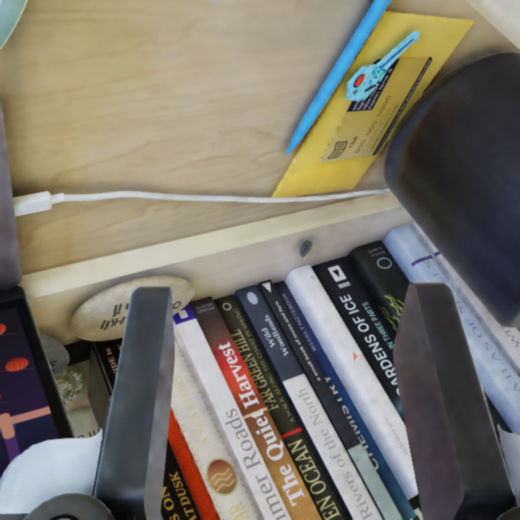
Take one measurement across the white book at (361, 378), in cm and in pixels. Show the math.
Real span ≈ 2.6 cm
Endpoints: (344, 388), (373, 372)
Span in the image = √((373 − 344)² + (388 − 372)²) = 33 px
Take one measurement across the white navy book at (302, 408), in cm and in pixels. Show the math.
Real span ≈ 2.2 cm
Endpoints: (293, 413), (318, 400)
Span in the image = √((318 − 293)² + (413 − 400)²) = 28 px
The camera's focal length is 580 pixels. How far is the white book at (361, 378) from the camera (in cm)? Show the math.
Depth = focal length × real span / span in the image = 580 × 2.6 / 33 = 45.7 cm
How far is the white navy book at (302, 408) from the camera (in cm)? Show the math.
Depth = focal length × real span / span in the image = 580 × 2.2 / 28 = 45.6 cm
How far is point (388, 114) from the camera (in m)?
0.40
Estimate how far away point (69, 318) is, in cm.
39.7
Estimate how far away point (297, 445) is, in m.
0.42
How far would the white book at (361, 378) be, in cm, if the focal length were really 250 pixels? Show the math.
Depth = focal length × real span / span in the image = 250 × 2.6 / 33 = 19.7 cm
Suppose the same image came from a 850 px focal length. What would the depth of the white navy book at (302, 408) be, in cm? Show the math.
Depth = focal length × real span / span in the image = 850 × 2.2 / 28 = 66.8 cm
